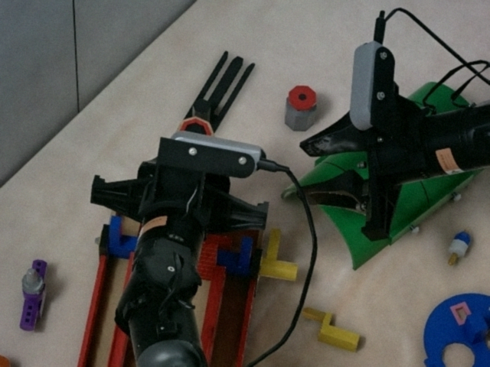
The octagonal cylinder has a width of 0.03 metres.
